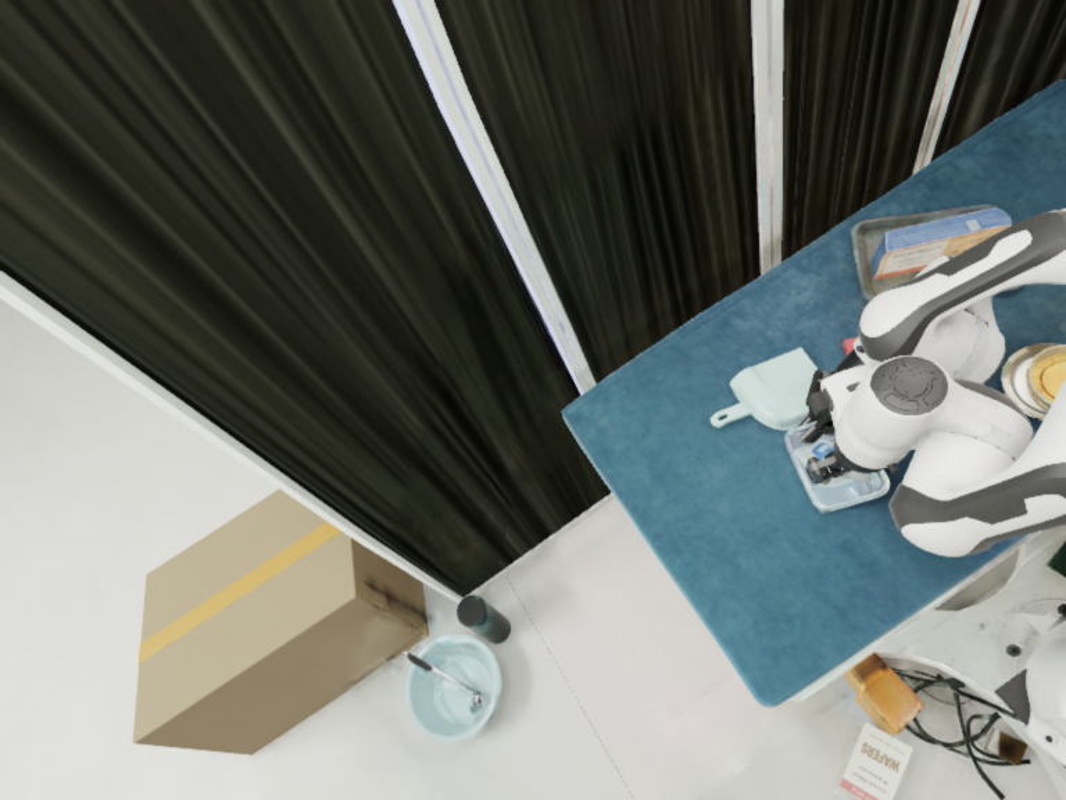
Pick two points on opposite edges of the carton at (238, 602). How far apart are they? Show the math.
Actual size ≈ 55.0 cm
Opposite edges: (197, 541), (312, 714)
Size in the image = √((312 − 197)² + (714 − 541)²) = 208 px
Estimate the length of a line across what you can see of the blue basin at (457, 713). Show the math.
Actual size ≈ 25.2 cm
Opposite edges: (405, 688), (502, 688)
Size in the image = 502 − 405 = 97 px
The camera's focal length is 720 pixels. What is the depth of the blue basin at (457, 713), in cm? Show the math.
Depth = focal length × actual size / size in the image = 720 × 25.2 / 97 = 187.1 cm
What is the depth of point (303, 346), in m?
0.976
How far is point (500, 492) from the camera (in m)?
1.547
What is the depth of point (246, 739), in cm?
180.4
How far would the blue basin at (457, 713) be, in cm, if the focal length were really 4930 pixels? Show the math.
Depth = focal length × actual size / size in the image = 4930 × 25.2 / 97 = 1280.8 cm
